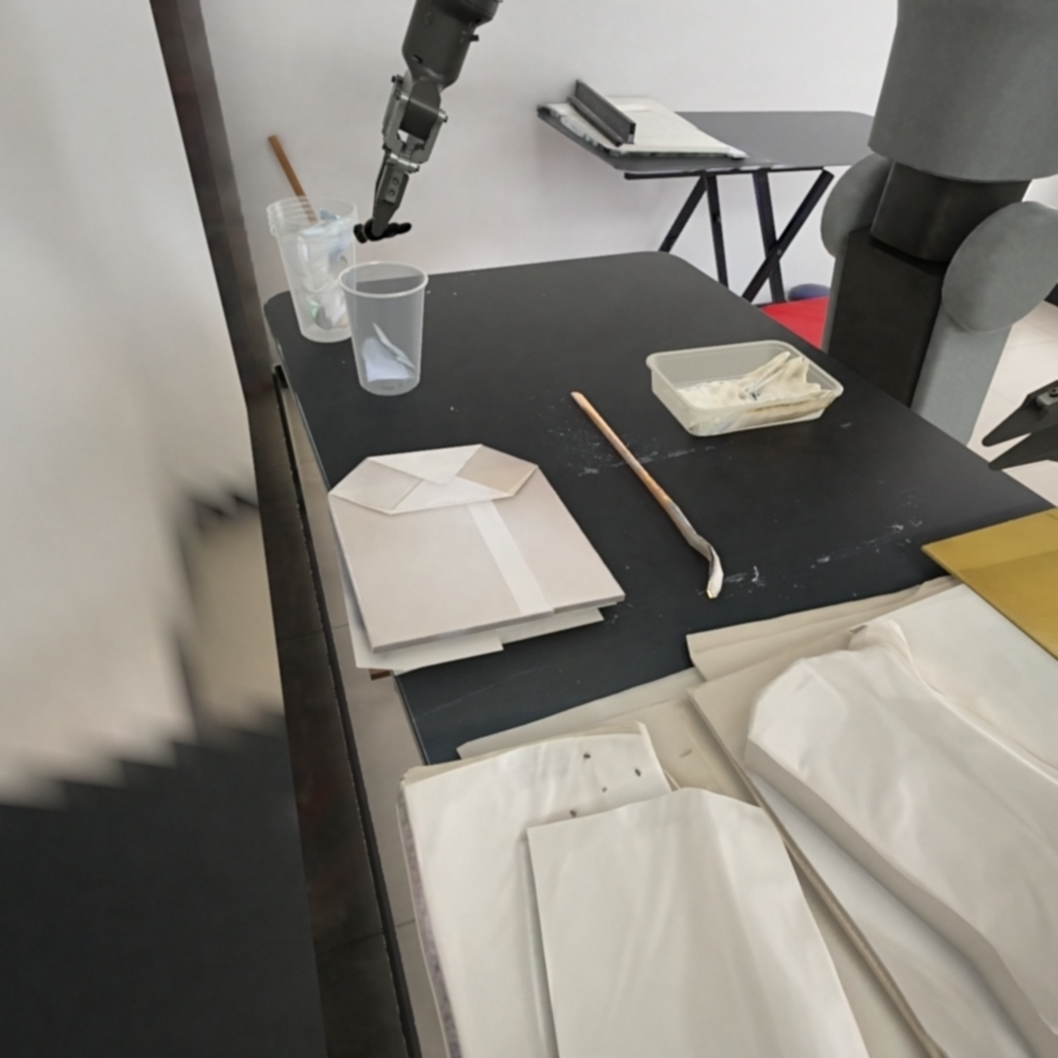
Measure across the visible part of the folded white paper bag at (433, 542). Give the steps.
Physical size ≈ 17.5 cm
Edges: (345, 561), (570, 514)
Size in the image = √((570 - 345)² + (561 - 514)²) = 230 px
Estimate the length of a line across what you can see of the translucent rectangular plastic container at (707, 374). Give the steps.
Physical size ≈ 17.8 cm
Edges: (657, 396), (831, 377)
Size in the image = √((831 - 657)² + (396 - 377)²) = 175 px
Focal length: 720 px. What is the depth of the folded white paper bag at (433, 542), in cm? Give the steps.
Depth = focal length · physical size / size in the image = 720 · 17.5 / 230 = 54.8 cm
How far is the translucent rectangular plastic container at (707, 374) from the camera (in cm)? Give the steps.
Depth = focal length · physical size / size in the image = 720 · 17.8 / 175 = 73.2 cm
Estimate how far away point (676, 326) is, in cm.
89.1
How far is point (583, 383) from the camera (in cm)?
76.9
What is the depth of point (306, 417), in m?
0.691
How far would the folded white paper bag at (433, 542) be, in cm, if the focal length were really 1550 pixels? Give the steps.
Depth = focal length · physical size / size in the image = 1550 · 17.5 / 230 = 117.9 cm
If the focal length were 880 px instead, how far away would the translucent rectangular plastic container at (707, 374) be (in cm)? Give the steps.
Depth = focal length · physical size / size in the image = 880 · 17.8 / 175 = 89.5 cm
